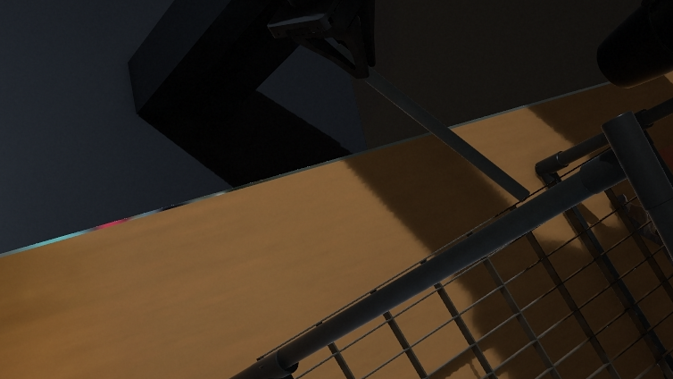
For this image, determine the depth of the spot at column 54, row 12. Tell me briefly. Answer: Around 5.0ft.
How far from the camera would you say the dark grey bar @ column 386, row 89 is? Tell me briefly. Answer: It's roughly 3.4ft from the lens.
how much deeper in the frame is the spot at column 9, row 130 than the spot at column 415, row 290
Tell me briefly. Answer: Just about 2.5ft.
How far are the spot at column 322, row 122 and the dark grey bar @ column 386, row 89 from each other? Tell me briefly. Answer: About 2.1ft, straight-line.
How far away from the viewer does the spot at column 220, row 112 sit? Tell me briefly. Answer: 5.2ft from the camera.
From where the camera is, is the spot at column 322, row 122 the more distant one compared to the spot at column 77, row 218? (Y/N) Answer: Y
Does the spot at column 283, row 166 fall at a range of less than 2ft from the camera? (Y/N) Answer: N
